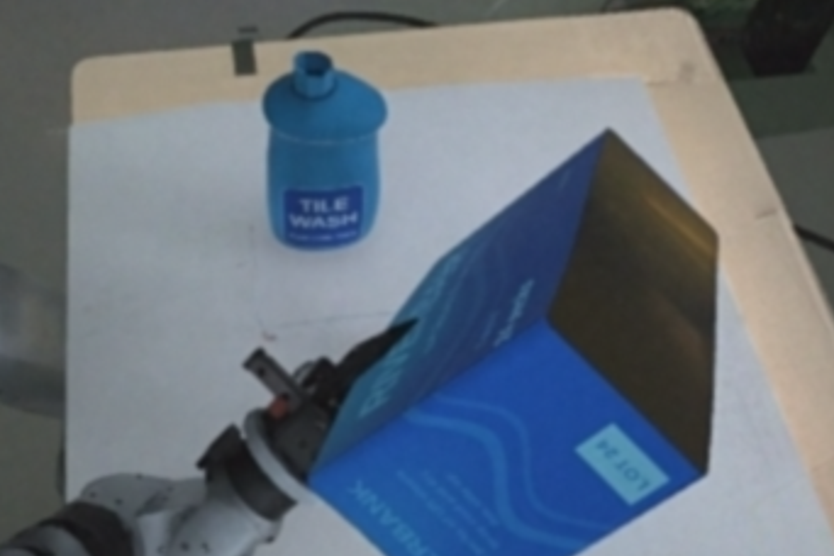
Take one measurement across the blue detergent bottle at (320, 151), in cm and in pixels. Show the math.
True size ≈ 7.8 cm
Edge pixels: (265, 151), (377, 151)
Size in the image = 377 - 265 = 112 px
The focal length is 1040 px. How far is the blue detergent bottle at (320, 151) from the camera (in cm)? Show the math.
Distance from the camera = focal length × true size / size in the image = 1040 × 7.8 / 112 = 72.4 cm
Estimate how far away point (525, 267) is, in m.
0.538
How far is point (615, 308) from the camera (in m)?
0.496
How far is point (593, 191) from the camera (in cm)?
57.3
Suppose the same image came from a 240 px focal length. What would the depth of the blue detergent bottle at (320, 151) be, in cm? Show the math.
Distance from the camera = focal length × true size / size in the image = 240 × 7.8 / 112 = 16.7 cm
